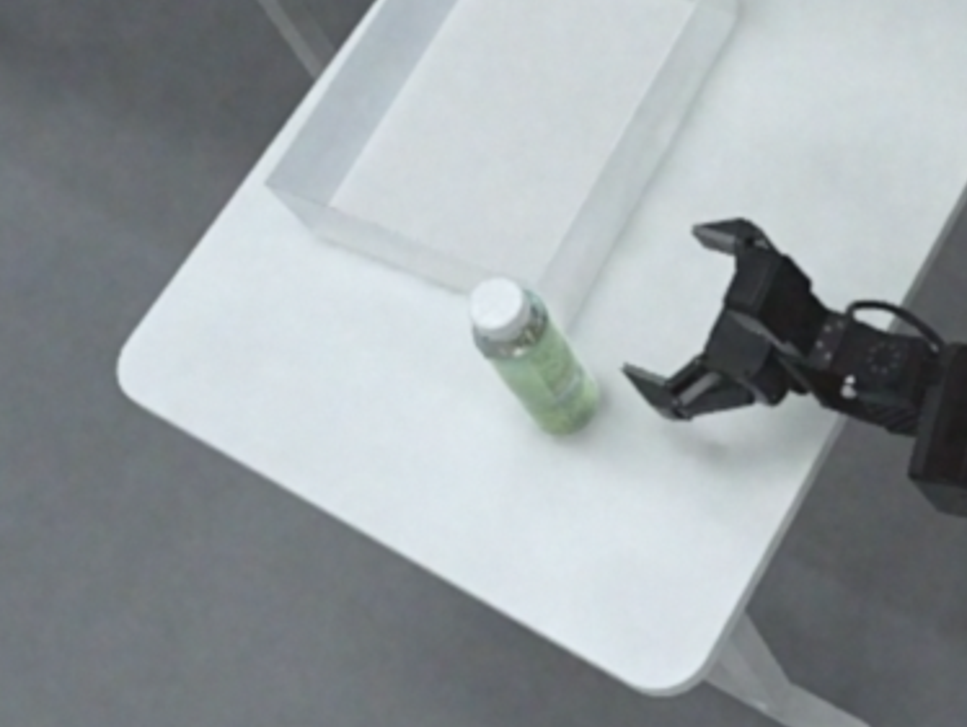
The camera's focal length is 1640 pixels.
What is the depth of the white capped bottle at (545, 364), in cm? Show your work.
Real span ≈ 5.5 cm
Edges: (509, 391), (571, 346)
Span in pixels = √((571 − 509)² + (391 − 346)²) = 77 px
Depth = focal length × real span ÷ span in pixels = 1640 × 5.5 ÷ 77 = 117.1 cm
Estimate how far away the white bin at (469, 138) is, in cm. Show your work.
Real span ≈ 28.0 cm
Edges: (377, 12), (658, 166)
Span in pixels = √((658 − 377)² + (166 − 12)²) = 320 px
Depth = focal length × real span ÷ span in pixels = 1640 × 28.0 ÷ 320 = 143.5 cm
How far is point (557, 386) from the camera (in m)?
1.181
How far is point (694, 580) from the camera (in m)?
1.174
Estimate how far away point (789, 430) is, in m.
1.214
